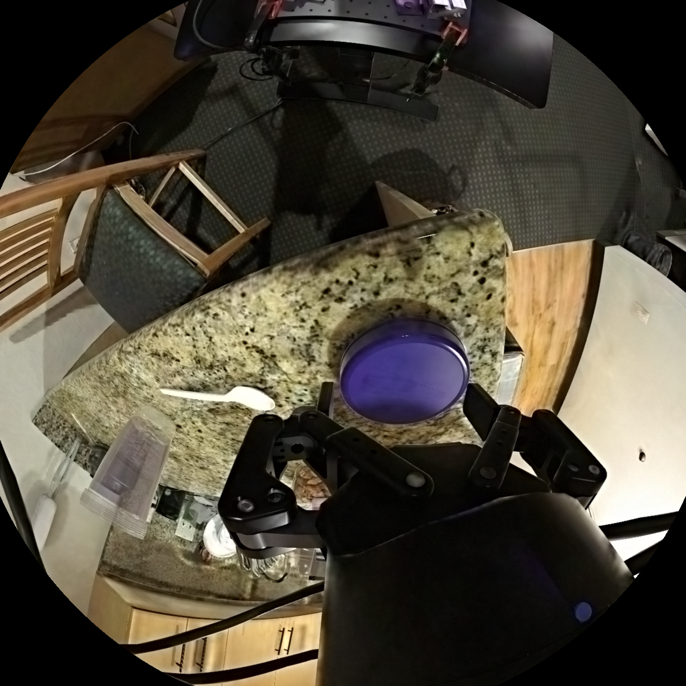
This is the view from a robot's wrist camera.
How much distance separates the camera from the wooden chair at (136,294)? Depth: 56.1 centimeters.
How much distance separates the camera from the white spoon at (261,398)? Depth: 25.9 centimeters.
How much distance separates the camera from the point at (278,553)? Depth: 6.5 centimeters.
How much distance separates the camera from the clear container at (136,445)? Depth: 24.6 centimeters.
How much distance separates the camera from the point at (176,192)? Depth: 93.1 centimeters.
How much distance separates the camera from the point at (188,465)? Depth: 44.9 centimeters.
